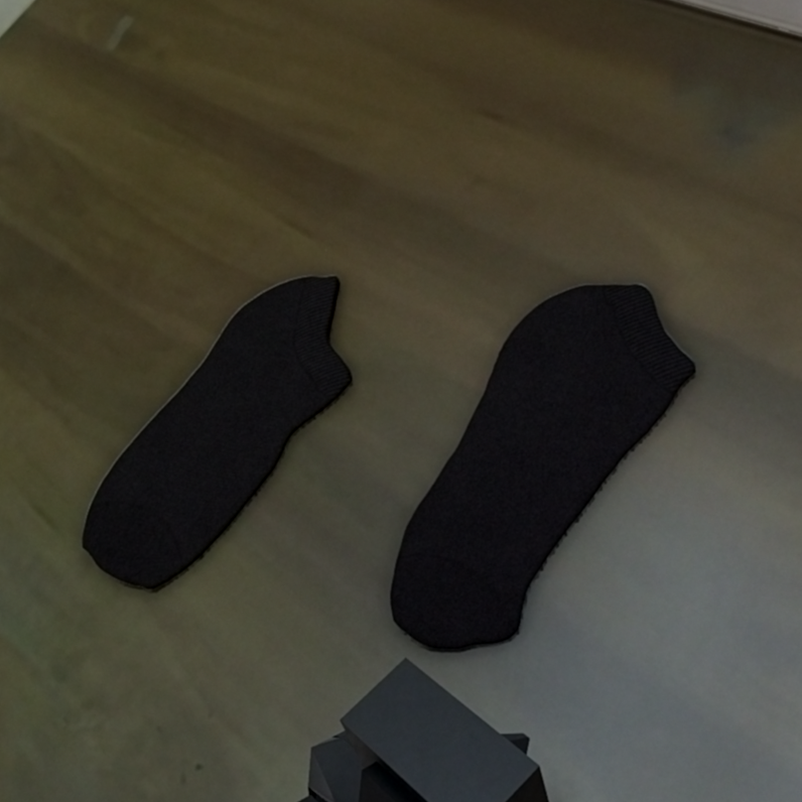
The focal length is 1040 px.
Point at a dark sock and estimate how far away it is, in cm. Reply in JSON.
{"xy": [217, 452], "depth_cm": 54.8}
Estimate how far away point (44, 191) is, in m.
0.71
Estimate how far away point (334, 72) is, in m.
0.66
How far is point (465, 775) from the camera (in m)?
0.23
